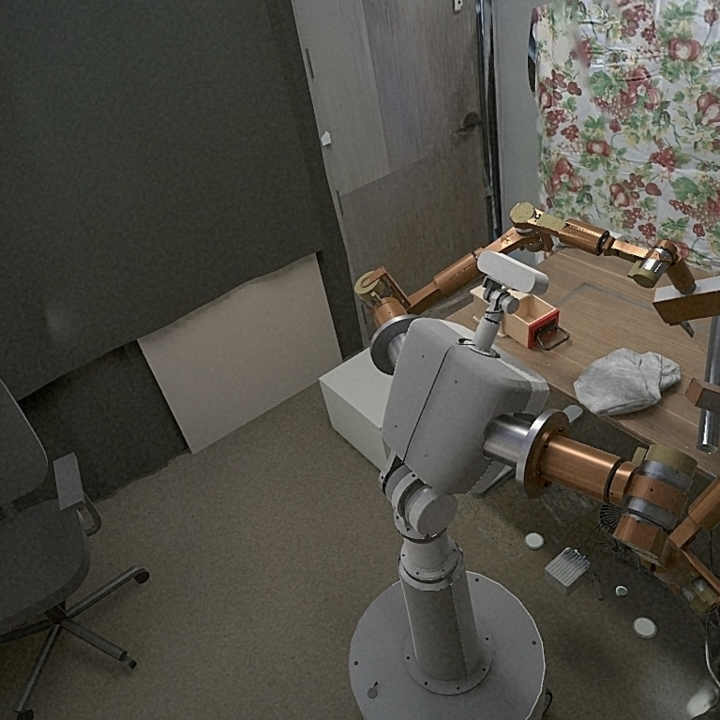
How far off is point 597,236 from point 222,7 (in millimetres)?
1708

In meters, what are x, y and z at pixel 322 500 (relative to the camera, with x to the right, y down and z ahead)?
(-0.164, 0.604, 2.751)

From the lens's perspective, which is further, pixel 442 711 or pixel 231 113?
pixel 231 113

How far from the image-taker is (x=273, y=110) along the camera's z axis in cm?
258.9

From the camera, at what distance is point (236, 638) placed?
2306 millimetres

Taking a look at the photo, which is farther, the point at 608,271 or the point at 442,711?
the point at 608,271

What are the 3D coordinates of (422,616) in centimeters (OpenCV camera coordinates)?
(15.2, 62.5, 155.5)

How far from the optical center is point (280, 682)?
214.8cm

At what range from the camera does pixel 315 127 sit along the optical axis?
9.266 feet

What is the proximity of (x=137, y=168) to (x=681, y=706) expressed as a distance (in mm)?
2531

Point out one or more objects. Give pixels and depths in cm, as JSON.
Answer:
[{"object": "drawer", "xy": [531, 316], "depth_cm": 201.7}, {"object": "wrinkled grey cloth", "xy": [610, 381], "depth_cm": 165.4}]

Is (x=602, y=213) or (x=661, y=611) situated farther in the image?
(x=602, y=213)

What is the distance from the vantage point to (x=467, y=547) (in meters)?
2.429

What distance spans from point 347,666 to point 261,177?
1.916m

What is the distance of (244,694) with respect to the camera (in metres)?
2.140

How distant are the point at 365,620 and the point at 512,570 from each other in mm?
678

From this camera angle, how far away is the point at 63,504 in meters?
2.014

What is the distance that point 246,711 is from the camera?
2.095 m
